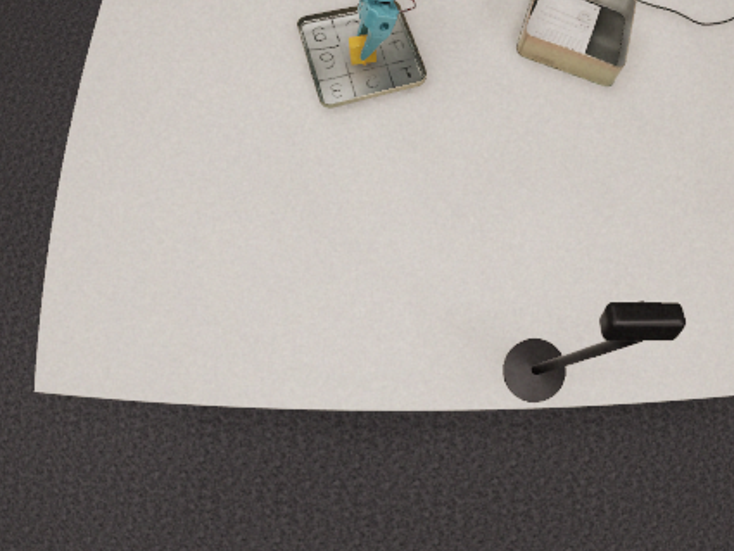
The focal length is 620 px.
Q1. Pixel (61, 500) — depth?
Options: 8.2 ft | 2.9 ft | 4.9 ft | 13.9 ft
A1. 4.9 ft

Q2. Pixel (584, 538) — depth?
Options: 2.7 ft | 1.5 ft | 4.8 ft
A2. 4.8 ft

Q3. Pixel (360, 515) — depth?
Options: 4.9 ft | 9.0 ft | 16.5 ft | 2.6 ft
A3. 4.9 ft

